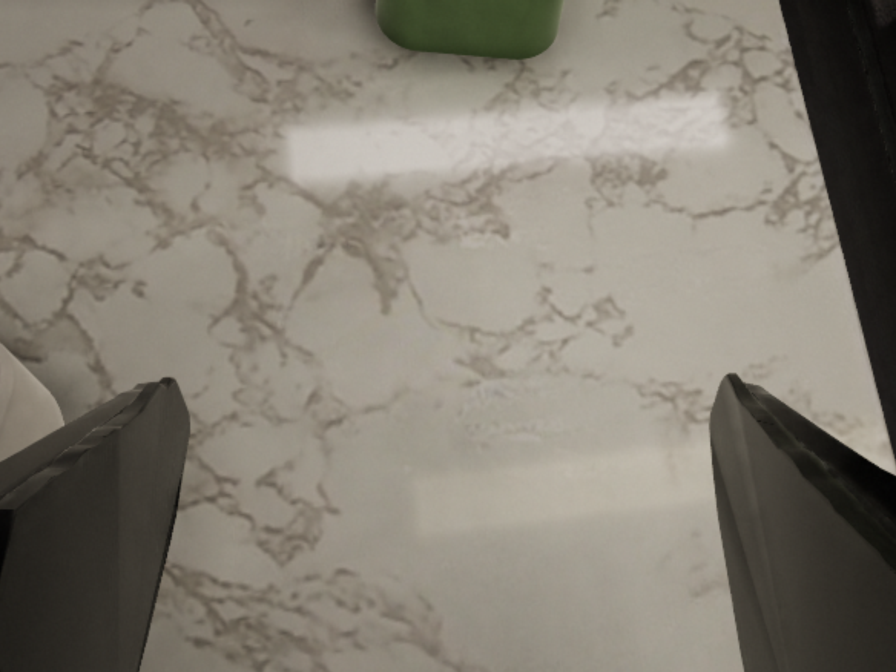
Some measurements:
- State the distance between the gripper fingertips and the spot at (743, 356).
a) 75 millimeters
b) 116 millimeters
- b
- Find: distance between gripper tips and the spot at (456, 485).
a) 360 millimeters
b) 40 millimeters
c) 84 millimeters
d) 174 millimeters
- c
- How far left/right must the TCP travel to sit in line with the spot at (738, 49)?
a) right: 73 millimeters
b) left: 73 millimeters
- a
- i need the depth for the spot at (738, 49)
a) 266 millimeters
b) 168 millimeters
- a
